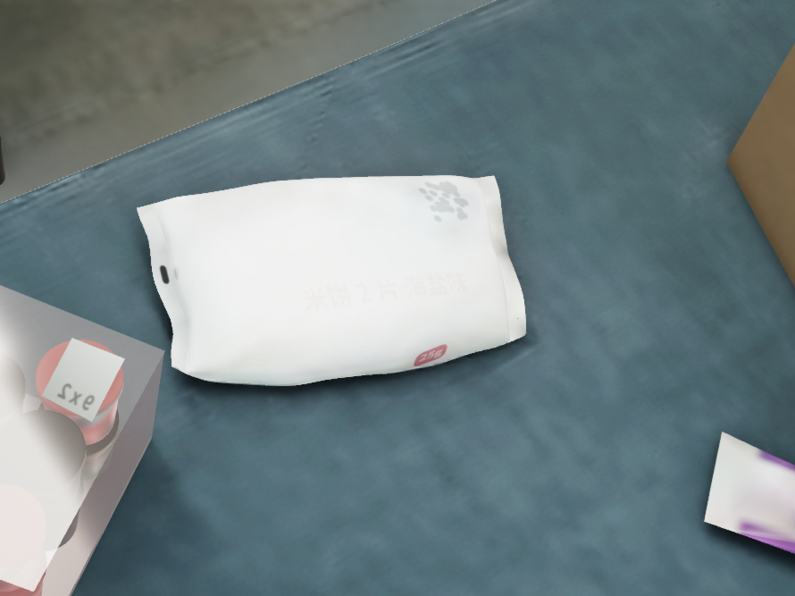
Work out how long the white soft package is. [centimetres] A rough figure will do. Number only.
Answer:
17
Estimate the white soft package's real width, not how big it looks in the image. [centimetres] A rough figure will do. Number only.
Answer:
10
